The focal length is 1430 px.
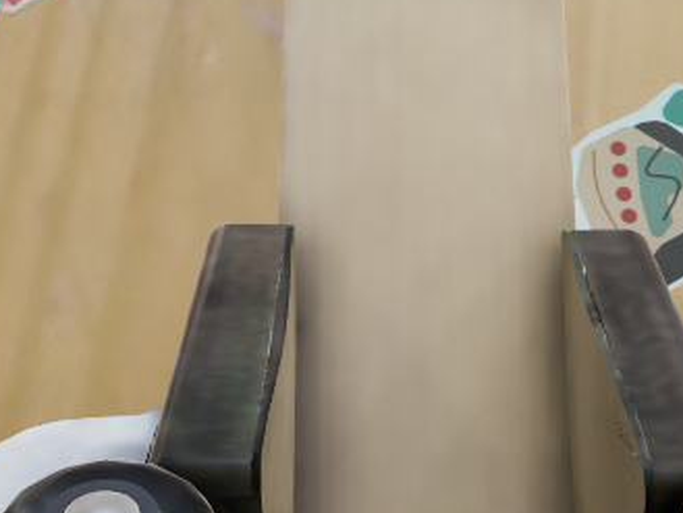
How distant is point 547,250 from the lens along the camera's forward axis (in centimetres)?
11.7

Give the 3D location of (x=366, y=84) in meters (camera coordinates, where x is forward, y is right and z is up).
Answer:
(0.123, 0.002, 0.015)

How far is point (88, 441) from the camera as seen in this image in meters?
0.093

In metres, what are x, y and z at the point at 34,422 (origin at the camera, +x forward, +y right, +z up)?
(0.253, -0.053, -0.029)

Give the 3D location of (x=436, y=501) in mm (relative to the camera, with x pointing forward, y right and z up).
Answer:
(111, 7, -18)

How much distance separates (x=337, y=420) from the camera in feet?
0.371

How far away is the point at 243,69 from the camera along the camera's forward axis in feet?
0.904

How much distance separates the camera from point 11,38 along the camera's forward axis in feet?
0.917

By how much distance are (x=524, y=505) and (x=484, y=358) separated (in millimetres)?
12

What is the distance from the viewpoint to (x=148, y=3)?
281 mm

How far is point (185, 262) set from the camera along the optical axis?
0.262 metres

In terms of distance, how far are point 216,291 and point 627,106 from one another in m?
0.179

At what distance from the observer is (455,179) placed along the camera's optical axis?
119mm

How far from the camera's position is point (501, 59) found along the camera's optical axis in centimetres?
12.3
